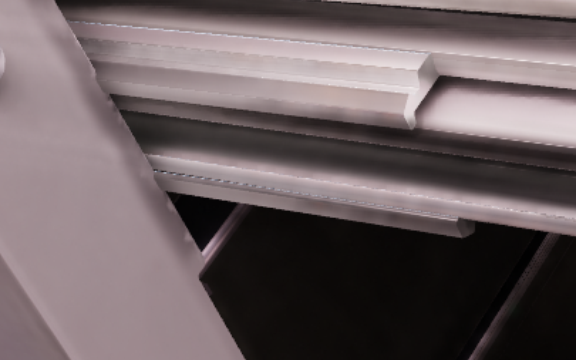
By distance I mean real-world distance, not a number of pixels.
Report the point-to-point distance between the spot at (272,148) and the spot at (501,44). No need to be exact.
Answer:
About 6 cm.
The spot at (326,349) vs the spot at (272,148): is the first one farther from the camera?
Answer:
Yes.
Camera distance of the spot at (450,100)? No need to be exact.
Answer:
About 31 cm.
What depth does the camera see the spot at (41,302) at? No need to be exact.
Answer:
About 34 cm.
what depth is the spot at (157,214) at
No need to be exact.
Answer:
About 36 cm.
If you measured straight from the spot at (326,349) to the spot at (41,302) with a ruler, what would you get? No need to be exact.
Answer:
About 8 cm.
